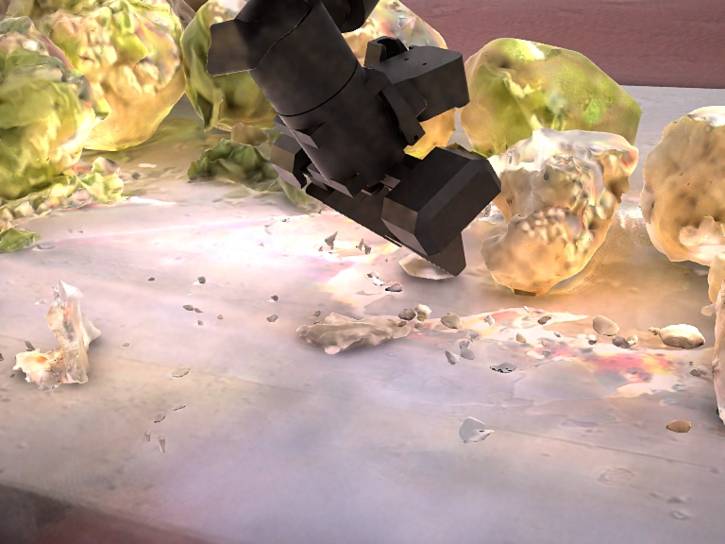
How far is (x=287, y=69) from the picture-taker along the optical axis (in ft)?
1.695

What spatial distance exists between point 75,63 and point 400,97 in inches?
16.96

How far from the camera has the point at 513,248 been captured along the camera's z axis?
584 mm

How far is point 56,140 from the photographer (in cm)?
79.9

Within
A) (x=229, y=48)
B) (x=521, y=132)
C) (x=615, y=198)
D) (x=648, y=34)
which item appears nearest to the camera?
(x=229, y=48)

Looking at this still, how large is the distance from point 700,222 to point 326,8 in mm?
261

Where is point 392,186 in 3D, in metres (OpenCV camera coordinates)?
(0.018, -0.053, 0.578)

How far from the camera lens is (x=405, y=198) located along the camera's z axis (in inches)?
20.83

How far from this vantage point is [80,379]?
529mm

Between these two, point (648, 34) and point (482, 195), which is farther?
point (648, 34)

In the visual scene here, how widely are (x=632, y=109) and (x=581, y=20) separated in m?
0.660

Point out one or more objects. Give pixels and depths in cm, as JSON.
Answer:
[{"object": "green scrap", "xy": [18, 237], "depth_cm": 73.6}, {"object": "jagged fragment", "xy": [68, 320], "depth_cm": 52.0}, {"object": "vegetable trimmings", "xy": [99, 181], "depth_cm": 86.2}]

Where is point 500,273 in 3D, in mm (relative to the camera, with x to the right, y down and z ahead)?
(88, 1, 598)

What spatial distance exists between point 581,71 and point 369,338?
335 mm

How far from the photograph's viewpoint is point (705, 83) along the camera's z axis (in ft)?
3.711

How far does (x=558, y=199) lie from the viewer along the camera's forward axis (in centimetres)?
57.4

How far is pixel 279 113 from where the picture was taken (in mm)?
550

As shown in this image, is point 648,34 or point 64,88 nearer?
point 64,88
